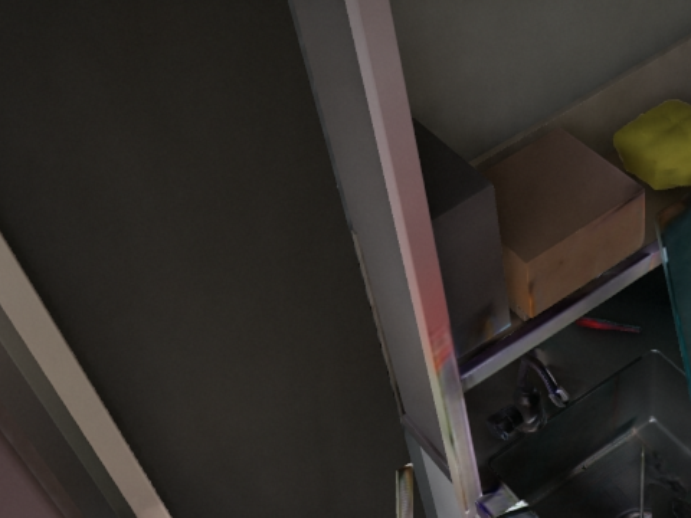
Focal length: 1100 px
Give me the depth of the metallic tap at 531,406. 1.67 meters
Kindly provide the distance between the brown cardboard box at 557,177 and the slender handled utensil at 593,324. 0.42 meters
Depth of the slender handled utensil at 593,324 from the viewer? 1.82 meters
I'd like to know the distance between the spot at pixel 196,517 and the dark tap knob at 506,416. 0.49 meters
dist the metallic tap at 531,406 to the yellow bag at 690,146? 0.45 meters
Is the spot at pixel 241,56 further back in the scene than the dark tap knob at 506,416? (Y/N) N
Please compute the straight-line distance between the spot at pixel 602,292 and the spot at pixel 213,194. 0.56 meters
What's the depth of the brown cardboard box at 557,177 in this frame? 1.48 meters
